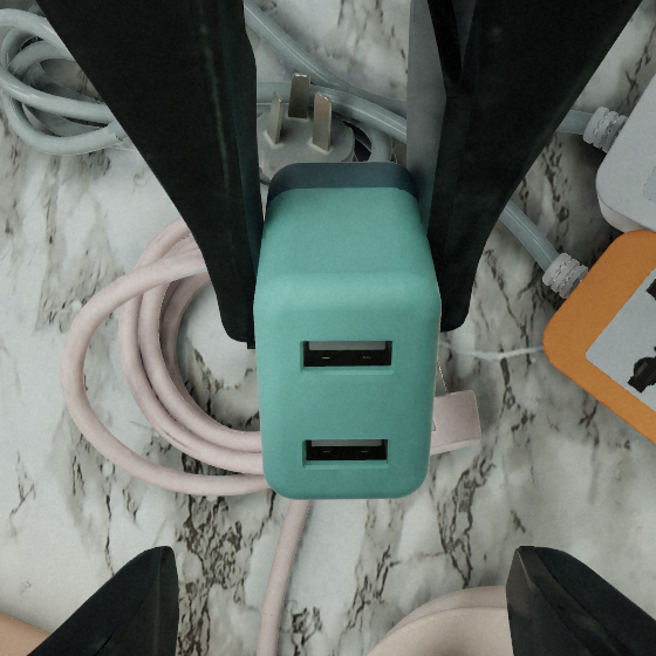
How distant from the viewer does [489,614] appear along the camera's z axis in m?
0.267

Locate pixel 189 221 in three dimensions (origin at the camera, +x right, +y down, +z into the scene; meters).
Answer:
(-0.021, -0.016, 0.135)

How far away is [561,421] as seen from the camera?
11.57 inches

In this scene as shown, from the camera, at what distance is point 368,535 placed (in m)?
0.313

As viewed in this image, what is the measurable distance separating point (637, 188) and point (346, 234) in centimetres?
15.8

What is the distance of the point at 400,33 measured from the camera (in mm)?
321

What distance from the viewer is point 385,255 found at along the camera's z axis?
127 mm

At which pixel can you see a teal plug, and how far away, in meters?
(377, 326), 0.123 meters

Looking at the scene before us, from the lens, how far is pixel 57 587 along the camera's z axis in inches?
13.96

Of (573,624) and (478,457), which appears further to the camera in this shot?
(478,457)

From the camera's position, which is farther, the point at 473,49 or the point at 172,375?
the point at 172,375

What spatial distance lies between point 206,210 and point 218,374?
20.8 cm

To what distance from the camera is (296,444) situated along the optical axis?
0.442 ft

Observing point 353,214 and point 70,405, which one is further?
point 70,405

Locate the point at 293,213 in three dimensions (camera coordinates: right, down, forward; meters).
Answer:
(-0.005, -0.018, 0.139)

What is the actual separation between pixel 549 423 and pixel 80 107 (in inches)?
8.25

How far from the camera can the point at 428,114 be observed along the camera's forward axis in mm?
136

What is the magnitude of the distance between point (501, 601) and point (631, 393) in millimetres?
76
